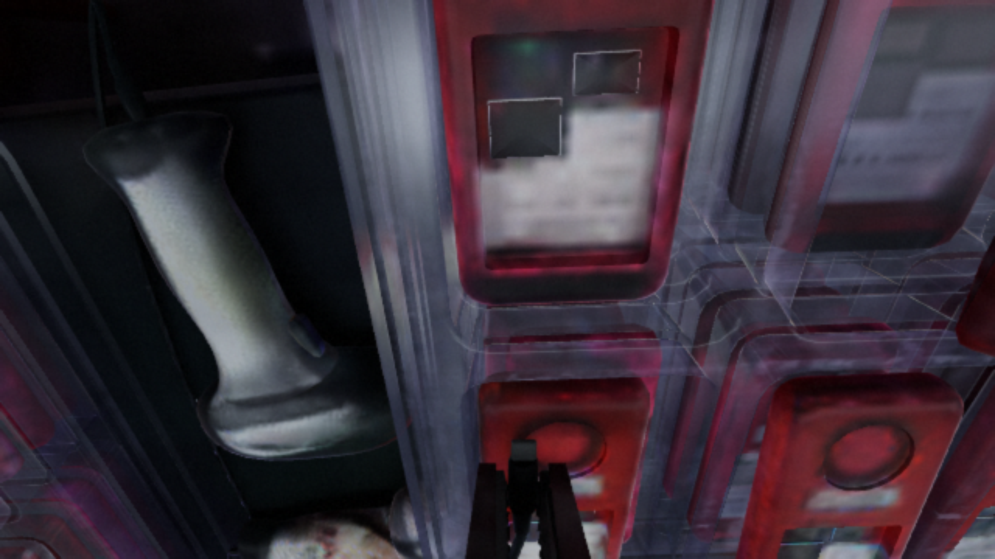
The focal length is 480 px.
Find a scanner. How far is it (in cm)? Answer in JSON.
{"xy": [157, 166], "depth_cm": 15.9}
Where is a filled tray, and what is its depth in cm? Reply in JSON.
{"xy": [81, 382], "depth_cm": 21.2}
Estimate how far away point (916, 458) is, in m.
0.143
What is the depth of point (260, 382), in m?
0.188
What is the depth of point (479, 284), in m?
0.114
